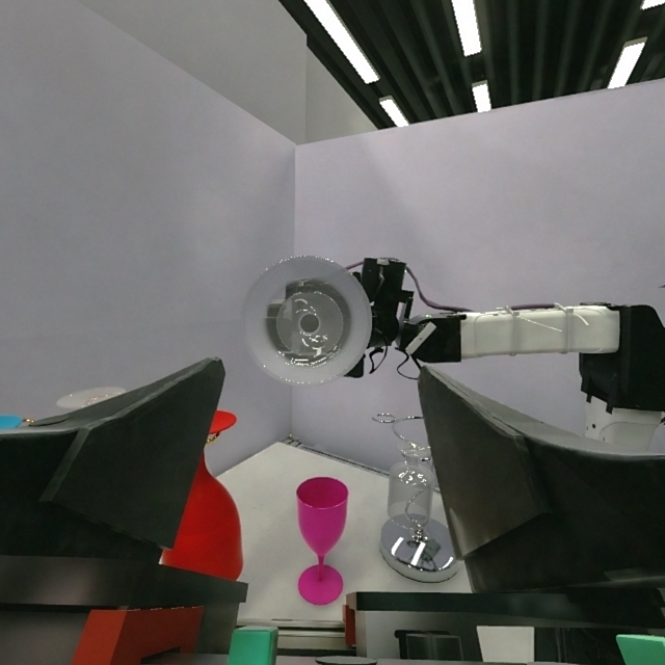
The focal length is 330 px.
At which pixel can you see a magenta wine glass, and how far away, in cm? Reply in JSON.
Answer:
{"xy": [322, 523], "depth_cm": 49.0}

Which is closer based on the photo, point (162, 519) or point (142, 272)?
point (162, 519)

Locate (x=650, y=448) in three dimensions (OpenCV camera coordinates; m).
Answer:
(0.636, 0.231, 0.660)

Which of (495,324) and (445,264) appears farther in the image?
(445,264)

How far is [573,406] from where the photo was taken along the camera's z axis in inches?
28.31

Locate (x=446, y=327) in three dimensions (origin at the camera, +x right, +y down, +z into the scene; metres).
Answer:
(0.140, -0.006, 0.406)

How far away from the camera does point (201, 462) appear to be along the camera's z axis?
1.128ft

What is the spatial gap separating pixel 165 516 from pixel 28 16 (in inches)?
28.90

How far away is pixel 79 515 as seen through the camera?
2.78 inches

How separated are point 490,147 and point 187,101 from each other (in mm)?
666

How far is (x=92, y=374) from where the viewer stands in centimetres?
59.2

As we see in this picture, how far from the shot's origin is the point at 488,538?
0.089m

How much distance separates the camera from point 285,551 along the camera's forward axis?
61.6 cm

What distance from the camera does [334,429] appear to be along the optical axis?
1.044 meters

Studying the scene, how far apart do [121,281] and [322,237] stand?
0.556m

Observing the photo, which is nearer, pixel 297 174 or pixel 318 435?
pixel 297 174

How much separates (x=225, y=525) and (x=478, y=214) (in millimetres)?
785

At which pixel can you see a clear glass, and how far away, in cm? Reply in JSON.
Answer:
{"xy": [298, 325], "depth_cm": 24.6}

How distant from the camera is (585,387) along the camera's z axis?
1.477 feet
